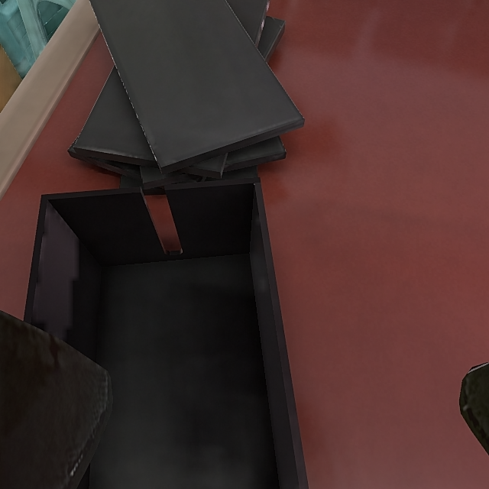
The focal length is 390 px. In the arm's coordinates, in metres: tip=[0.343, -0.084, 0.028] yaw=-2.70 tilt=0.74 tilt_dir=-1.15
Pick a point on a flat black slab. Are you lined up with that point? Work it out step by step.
Flat black slab: at (230, 101)
Going straight down, the gripper lands at: (258, 400)
Offset right in the image ~ -0.016 m
Offset up in the image ~ 0.159 m
Image right, in the arm's axes = (cos(yaw), sin(yaw)) = (cos(-2.70), sin(-2.70)) = (-0.904, -0.427)
Image up, in the arm's axes = (-sin(yaw), cos(yaw)) = (0.427, -0.904)
Move = offset right * image right + offset up * image up = -0.016 * (-0.904, -0.427) + 0.159 * (0.427, -0.904) = (0.082, -0.137) m
Target = tip + move = (0.343, -0.084) + (0.082, -0.137) = (0.425, -0.221) m
Distance to move = sqrt(0.082**2 + (-0.137)**2) = 0.160 m
Lined up (within 0.02 m)? 0.160 >= 0.02, so no
